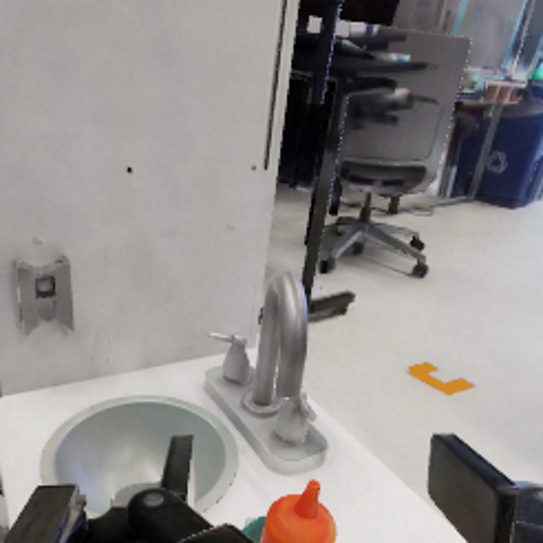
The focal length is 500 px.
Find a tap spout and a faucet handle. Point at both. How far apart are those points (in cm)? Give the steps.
Tap spout: pixel (290, 354), depth ~ 34.6 cm
Faucet handle: pixel (290, 429), depth ~ 41.7 cm
Offset in the image plane ~ 6.7 cm
Depth offset = 41.7 - 34.6 = 7.1 cm
Distance = sqrt(offset in the image plane**2 + depth offset**2) = sqrt(6.7**2 + 7.1**2) = 9.8 cm
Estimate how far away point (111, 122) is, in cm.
41.6
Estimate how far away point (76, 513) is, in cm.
10.5
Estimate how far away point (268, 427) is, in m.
0.447
